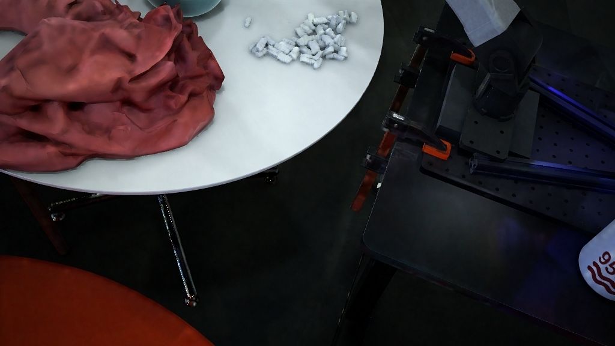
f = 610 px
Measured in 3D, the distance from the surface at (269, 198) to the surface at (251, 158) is 849 mm.
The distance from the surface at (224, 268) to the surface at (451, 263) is 948 mm.
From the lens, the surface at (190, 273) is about 1568 mm away.
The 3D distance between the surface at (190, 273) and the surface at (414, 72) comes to 825 mm.
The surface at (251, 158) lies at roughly 951 mm from the camera.
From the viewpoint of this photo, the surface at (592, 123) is 948 mm away.
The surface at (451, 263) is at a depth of 806 mm.
